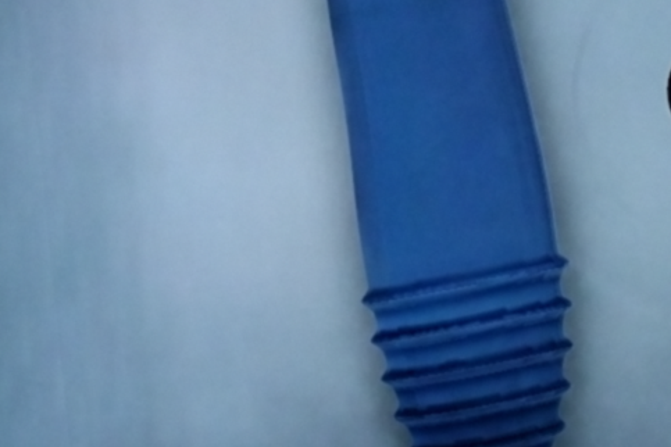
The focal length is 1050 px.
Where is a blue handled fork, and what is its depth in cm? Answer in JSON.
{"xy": [414, 97], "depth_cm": 11.8}
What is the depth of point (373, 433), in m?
0.140
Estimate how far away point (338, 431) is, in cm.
14.0
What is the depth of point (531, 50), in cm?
13.7
